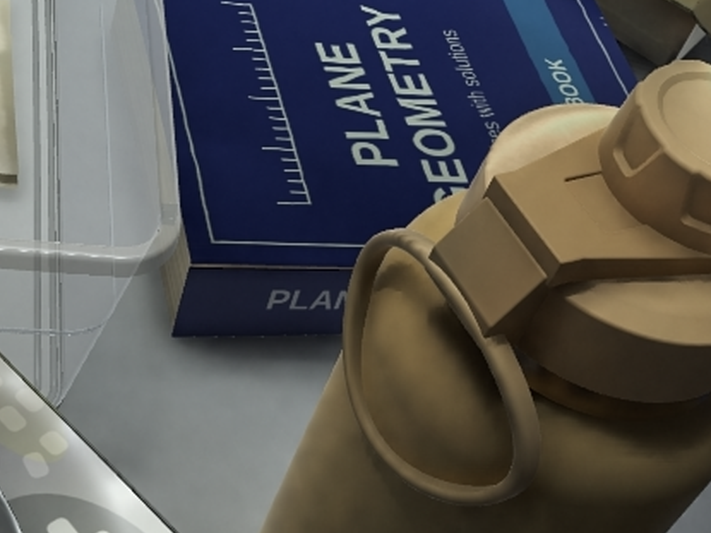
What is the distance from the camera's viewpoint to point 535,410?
28.5cm

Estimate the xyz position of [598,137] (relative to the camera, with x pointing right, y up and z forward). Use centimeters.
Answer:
(5.2, 2.7, 30.2)

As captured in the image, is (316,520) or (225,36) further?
(225,36)

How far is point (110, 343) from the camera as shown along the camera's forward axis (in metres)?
0.532

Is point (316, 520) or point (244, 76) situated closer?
point (316, 520)

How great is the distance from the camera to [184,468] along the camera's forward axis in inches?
19.88

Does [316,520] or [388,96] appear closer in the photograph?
[316,520]

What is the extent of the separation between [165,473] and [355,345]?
195 millimetres

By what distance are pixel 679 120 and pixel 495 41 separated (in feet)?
1.233

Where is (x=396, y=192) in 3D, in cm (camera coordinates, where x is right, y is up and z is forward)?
(1.7, 3.0, 57.0)

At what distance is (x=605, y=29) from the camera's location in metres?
0.689

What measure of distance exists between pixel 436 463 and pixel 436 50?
0.360 m

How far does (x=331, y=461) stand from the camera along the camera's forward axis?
345 millimetres

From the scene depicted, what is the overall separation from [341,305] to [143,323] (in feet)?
0.258

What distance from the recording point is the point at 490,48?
65.0 cm

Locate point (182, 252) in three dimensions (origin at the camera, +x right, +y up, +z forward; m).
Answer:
(-0.065, 0.005, 0.526)

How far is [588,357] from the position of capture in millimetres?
284

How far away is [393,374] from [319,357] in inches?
9.76

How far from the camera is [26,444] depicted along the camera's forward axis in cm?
34.1

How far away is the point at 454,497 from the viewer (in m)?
0.304

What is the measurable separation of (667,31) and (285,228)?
301mm
